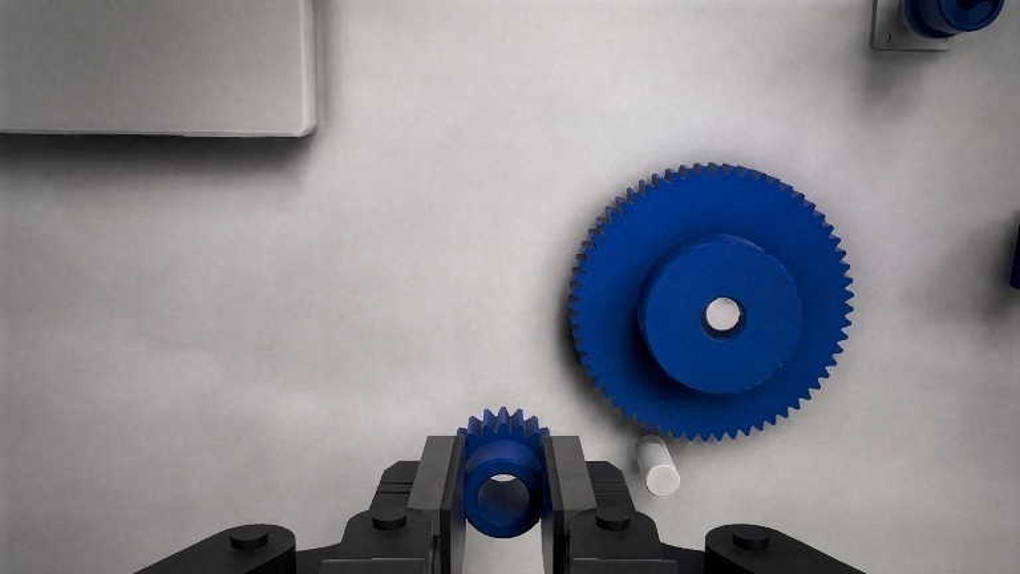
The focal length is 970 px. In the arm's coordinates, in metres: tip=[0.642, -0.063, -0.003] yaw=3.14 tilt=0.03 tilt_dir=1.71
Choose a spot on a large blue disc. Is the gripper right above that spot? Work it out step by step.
Large blue disc: at (796, 332)
Where the gripper would land: (503, 401)
Gap right in the picture ≈ 0.062 m
Gap up in the picture ≈ 0.022 m
Picture right, in the arm's axes = (cos(yaw), sin(yaw)) = (cos(3.14), sin(3.14)) = (-1.000, 0.002)
Picture up, in the arm's axes = (-sin(yaw), cos(yaw)) = (-0.002, -1.000)
Move = gap right × picture right + gap up × picture up = 0.062 × (-1.000, 0.002) + 0.022 × (-0.002, -1.000) = (-0.062, -0.022) m
Goal = tip + move = (0.642, -0.063) + (-0.062, -0.022) = (0.580, -0.085) m
Distance to move = √((-0.062)² + (-0.022)²) = 0.066 m
Lined up (within 0.02 m)? 0.066 ≥ 0.02, so no
